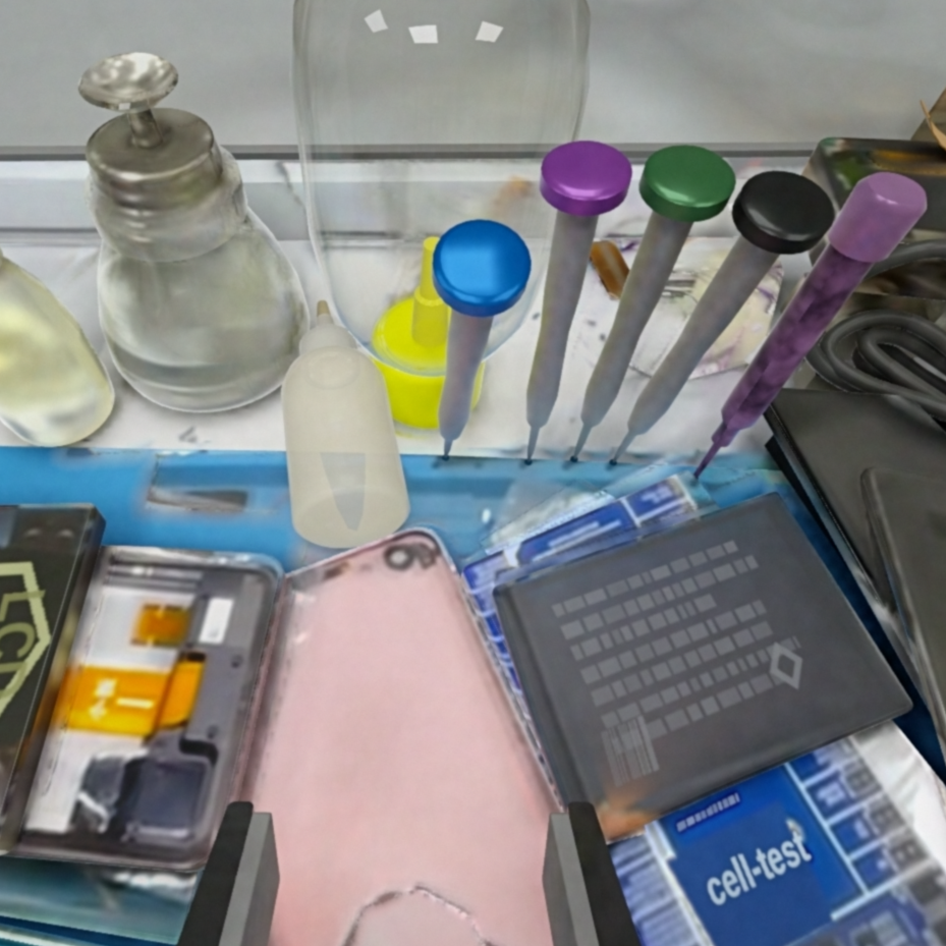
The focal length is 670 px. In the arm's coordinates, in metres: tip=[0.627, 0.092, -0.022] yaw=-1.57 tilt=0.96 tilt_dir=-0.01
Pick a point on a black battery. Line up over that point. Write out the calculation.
Black battery: at (617, 643)
Spot straight below the gripper: (409, 854)
Error right in the image ≈ 0.056 m
Error up in the image ≈ 0.049 m
Image right, in the arm's axes = (cos(yaw), sin(yaw)) = (cos(-1.57), sin(-1.57)) = (0.001, -1.000)
Image up, in the arm's axes = (-sin(yaw), cos(yaw)) = (1.000, 0.001)
Move = error right * image right + error up * image up = 0.056 * (0.001, -1.000) + 0.049 * (1.000, 0.001) = (0.049, -0.056) m
Target = tip + move = (0.627, 0.092) + (0.049, -0.056) = (0.676, 0.036) m
Distance to move = sqrt(0.049^2 + (-0.056)^2) = 0.074 m
Lined up to begin with (within 0.02 m)? 0.074 >= 0.02, so no
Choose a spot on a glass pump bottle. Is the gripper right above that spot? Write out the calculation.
Glass pump bottle: at (233, 333)
Spot straight below the gripper: (409, 854)
Error right in the image ≈ -0.060 m
Error up in the image ≈ 0.151 m
Image right, in the arm's axes = (cos(yaw), sin(yaw)) = (cos(-1.57), sin(-1.57)) = (0.001, -1.000)
Image up, in the arm's axes = (-sin(yaw), cos(yaw)) = (1.000, 0.001)
Move = error right * image right + error up * image up = -0.060 * (0.001, -1.000) + 0.151 * (1.000, 0.001) = (0.151, 0.060) m
Target = tip + move = (0.627, 0.092) + (0.151, 0.060) = (0.778, 0.152) m
Distance to move = sqrt(0.151^2 + 0.060^2) = 0.162 m
Lined up (within 0.02 m)? 0.162 >= 0.02, so no
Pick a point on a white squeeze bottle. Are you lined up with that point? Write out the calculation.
White squeeze bottle: at (360, 436)
Spot straight below the gripper: (409, 854)
Error right in the image ≈ -0.015 m
Error up in the image ≈ 0.110 m
Image right, in the arm's axes = (cos(yaw), sin(yaw)) = (cos(-1.57), sin(-1.57)) = (0.001, -1.000)
Image up, in the arm's axes = (-sin(yaw), cos(yaw)) = (1.000, 0.001)
Move = error right * image right + error up * image up = -0.015 * (0.001, -1.000) + 0.110 * (1.000, 0.001) = (0.110, 0.015) m
Target = tip + move = (0.627, 0.092) + (0.110, 0.015) = (0.737, 0.107) m
Distance to move = sqrt(0.110^2 + 0.015^2) = 0.111 m
Lined up (within 0.02 m)? 0.111 >= 0.02, so no
